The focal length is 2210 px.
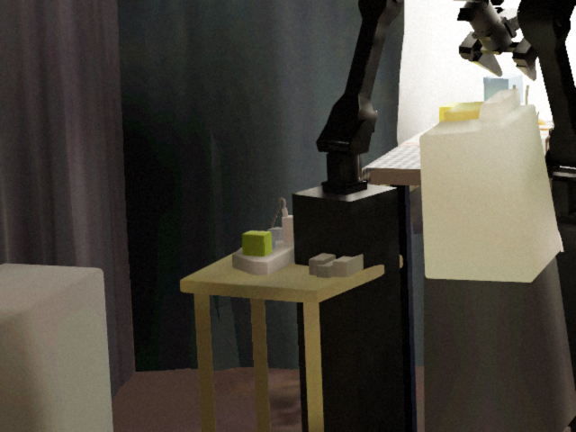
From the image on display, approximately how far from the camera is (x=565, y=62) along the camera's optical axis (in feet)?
12.141

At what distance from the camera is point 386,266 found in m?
4.127

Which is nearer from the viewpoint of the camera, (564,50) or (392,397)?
(564,50)

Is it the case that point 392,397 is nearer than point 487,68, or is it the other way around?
point 392,397

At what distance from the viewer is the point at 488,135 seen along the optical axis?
3457 millimetres

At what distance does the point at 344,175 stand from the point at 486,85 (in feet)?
1.986

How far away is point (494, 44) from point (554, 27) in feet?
2.439

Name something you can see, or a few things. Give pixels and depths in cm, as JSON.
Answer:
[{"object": "box", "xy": [471, 110], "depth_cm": 357.7}]

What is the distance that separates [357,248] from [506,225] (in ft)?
2.011

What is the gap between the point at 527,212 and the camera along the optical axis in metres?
3.511

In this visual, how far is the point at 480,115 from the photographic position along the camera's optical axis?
139.48 inches

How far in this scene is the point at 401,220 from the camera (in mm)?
4313

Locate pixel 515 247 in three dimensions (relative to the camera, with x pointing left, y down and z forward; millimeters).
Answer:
(-359, 50, 3486)

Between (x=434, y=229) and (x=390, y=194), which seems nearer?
(x=434, y=229)

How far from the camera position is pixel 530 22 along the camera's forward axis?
11.988 ft

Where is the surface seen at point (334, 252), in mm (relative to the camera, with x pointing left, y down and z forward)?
(-86, 67, 4072)

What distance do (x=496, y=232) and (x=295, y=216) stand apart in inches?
27.60

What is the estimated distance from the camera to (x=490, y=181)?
3474mm
